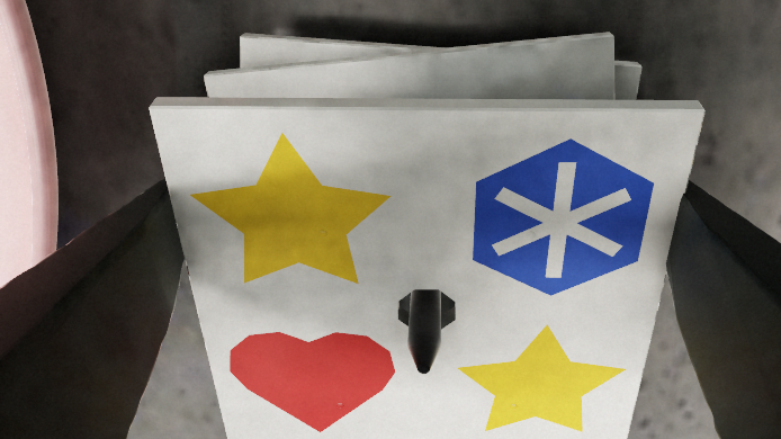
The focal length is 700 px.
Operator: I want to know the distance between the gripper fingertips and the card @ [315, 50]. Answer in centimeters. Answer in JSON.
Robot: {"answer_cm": 3.7}
